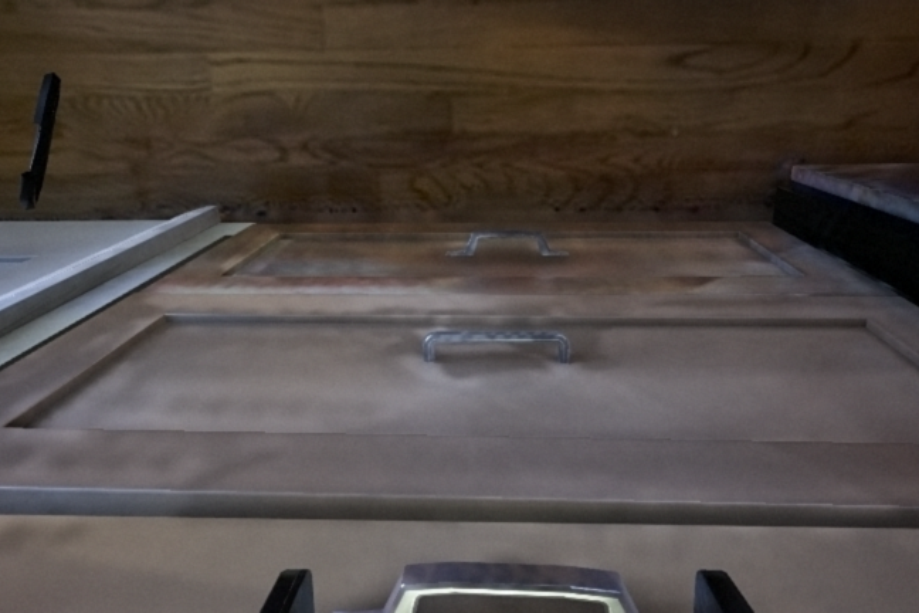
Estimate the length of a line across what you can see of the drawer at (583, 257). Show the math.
True size ≈ 67.5 cm
Opposite edges: (198, 256), (833, 259)
Apparent size = sqrt((833 - 198)^2 + (259 - 256)^2) = 635 px
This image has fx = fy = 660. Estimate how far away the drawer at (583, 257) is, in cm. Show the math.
Depth = focal length * true size / apparent size = 660 * 67.5 / 635 = 70.2 cm
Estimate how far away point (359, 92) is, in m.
0.938
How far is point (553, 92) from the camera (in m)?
0.928
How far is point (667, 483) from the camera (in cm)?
31.4
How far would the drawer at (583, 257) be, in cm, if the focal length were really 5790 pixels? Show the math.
Depth = focal length * true size / apparent size = 5790 * 67.5 / 635 = 615.5 cm
